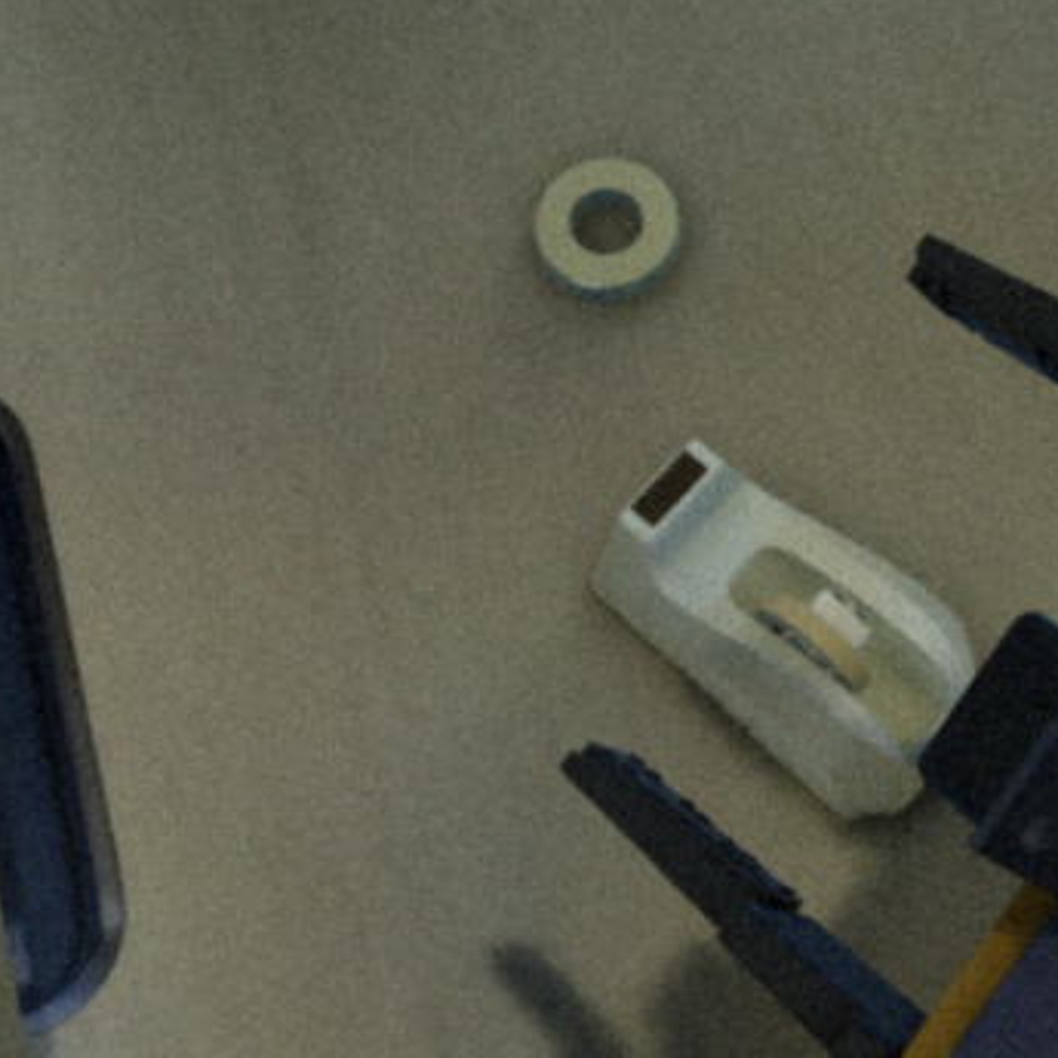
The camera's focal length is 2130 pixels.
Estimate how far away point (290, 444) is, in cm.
67.6
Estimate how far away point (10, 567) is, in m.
0.664
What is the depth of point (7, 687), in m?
0.650
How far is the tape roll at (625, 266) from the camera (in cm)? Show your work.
Physical span: about 4.9 cm
Opposite edges: (607, 159), (607, 304)
Span in the image = 304 - 159 = 145 px
Distance from the camera = focal length * physical span / span in the image = 2130 * 4.9 / 145 = 72.0 cm
